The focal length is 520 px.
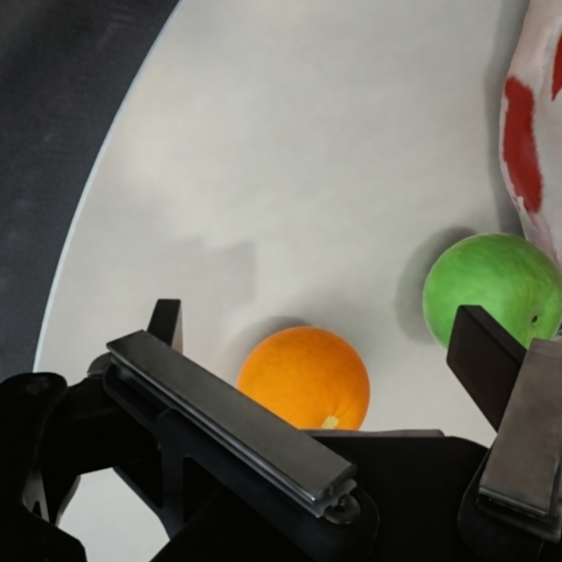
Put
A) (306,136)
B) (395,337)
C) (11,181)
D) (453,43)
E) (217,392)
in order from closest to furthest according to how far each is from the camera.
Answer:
(217,392)
(306,136)
(453,43)
(395,337)
(11,181)

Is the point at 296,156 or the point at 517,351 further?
the point at 296,156

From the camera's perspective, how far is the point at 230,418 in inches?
3.37

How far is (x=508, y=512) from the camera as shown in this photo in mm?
74

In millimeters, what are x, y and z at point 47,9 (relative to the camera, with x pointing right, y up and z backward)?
(-376, 436, -843)

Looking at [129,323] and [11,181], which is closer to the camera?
[129,323]

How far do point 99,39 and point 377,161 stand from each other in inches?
30.62

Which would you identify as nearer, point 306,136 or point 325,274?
point 306,136

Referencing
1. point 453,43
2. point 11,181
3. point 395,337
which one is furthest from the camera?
point 11,181

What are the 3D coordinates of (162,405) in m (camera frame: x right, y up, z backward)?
(-0.023, -0.024, -0.099)

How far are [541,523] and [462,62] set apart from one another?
280mm

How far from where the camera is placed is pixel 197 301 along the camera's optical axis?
0.877ft

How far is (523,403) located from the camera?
0.096 meters

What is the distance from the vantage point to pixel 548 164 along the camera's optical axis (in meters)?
0.301

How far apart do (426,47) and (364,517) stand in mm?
270

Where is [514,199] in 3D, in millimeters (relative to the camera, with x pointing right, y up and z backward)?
(148, 52, -337)

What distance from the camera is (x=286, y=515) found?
75 mm

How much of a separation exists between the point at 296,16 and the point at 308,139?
0.182ft

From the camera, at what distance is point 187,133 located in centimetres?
24.0

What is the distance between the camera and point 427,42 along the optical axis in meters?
0.282

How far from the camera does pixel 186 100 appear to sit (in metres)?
0.236

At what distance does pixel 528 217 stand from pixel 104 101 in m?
0.800

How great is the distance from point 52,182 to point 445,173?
2.610 ft
